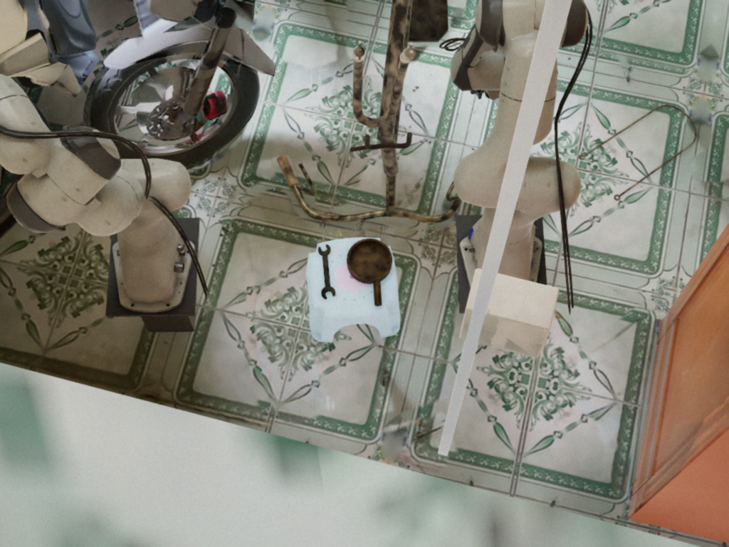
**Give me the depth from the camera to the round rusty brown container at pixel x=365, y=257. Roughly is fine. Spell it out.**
two hundred ninety-nine centimetres

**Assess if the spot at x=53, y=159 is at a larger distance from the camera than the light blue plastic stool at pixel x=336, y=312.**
no

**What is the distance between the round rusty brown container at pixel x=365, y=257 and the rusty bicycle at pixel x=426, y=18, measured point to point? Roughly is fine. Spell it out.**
seventy-six centimetres

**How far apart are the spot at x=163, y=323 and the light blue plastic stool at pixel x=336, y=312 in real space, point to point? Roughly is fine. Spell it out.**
forty-three centimetres

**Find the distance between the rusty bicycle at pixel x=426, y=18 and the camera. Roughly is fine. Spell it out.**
three hundred thirty-five centimetres

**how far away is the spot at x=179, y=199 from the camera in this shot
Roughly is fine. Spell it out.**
two hundred forty-eight centimetres

